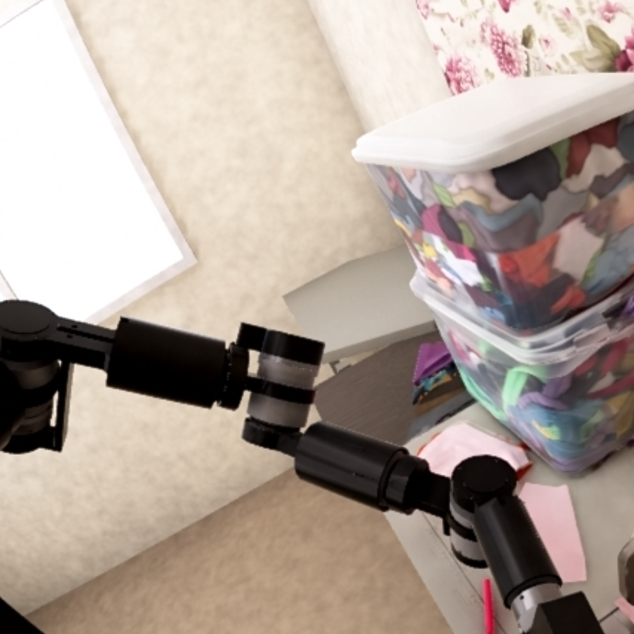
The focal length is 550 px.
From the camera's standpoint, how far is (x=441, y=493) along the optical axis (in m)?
0.52

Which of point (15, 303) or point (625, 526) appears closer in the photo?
point (15, 303)

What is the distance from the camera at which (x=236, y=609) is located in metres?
1.81

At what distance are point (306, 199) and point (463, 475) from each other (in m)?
1.68

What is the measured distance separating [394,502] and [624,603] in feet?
1.16

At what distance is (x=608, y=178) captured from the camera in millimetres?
599

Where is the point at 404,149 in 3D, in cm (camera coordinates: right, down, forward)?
(11.0, -22.0, 69.3)

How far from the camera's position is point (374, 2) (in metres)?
1.31

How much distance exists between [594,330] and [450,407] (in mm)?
576

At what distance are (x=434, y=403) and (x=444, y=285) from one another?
42.7cm

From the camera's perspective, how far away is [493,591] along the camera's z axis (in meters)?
0.67

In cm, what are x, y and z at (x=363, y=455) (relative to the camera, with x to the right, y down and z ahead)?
(4.5, 14.0, 54.7)

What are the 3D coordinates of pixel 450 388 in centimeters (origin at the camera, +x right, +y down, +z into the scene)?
(30.2, 16.2, 121.8)

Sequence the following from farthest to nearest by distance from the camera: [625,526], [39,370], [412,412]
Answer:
[412,412]
[625,526]
[39,370]

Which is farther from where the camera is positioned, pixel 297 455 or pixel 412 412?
pixel 412 412

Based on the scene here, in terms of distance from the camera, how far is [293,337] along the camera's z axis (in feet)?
2.03

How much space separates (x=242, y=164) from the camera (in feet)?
6.40

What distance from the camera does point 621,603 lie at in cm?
55.1

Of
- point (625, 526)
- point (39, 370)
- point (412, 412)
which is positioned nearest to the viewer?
point (39, 370)

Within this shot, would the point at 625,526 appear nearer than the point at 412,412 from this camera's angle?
Yes

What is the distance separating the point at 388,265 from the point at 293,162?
51.8 cm

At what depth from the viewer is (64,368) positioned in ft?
1.88

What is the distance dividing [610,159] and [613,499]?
1.593 feet
